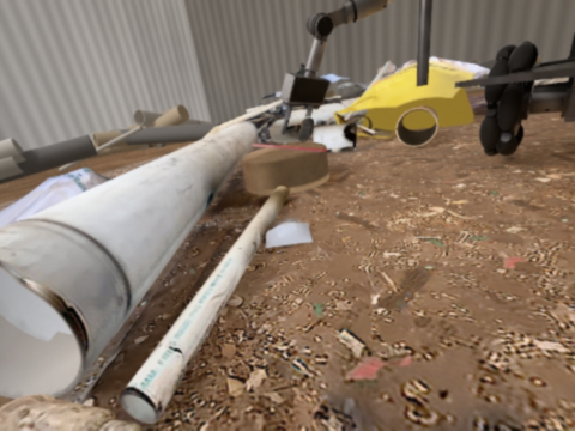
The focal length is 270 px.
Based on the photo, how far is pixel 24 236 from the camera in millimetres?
160

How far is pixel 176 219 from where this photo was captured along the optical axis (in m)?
0.30

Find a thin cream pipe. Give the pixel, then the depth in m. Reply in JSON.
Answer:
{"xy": [152, 399], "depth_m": 0.149}

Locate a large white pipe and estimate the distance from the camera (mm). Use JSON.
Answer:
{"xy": [22, 331], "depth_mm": 208}

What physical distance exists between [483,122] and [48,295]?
0.57m

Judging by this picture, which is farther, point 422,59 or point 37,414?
point 422,59

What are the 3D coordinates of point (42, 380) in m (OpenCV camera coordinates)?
(-0.181, 0.121, 0.186)

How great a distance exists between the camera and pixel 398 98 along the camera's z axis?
940 mm

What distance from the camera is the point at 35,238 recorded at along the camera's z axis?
0.528 ft

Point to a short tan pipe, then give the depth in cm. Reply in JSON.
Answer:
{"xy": [416, 138], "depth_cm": 83.9}

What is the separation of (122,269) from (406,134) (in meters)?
0.85

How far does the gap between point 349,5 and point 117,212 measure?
87.8 centimetres

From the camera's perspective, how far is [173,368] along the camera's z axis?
0.17 meters

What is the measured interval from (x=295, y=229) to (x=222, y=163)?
256mm

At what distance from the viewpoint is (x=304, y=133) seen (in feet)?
3.20

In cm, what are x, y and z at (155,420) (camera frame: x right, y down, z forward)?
(-7.8, 12.0, 15.4)

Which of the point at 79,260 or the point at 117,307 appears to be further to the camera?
the point at 117,307

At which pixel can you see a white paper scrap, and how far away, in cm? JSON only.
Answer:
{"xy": [297, 234], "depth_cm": 35.6}

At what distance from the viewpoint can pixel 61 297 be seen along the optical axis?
14.8 centimetres

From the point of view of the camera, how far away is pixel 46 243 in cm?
16.2

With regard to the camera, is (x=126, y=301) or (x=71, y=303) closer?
(x=71, y=303)
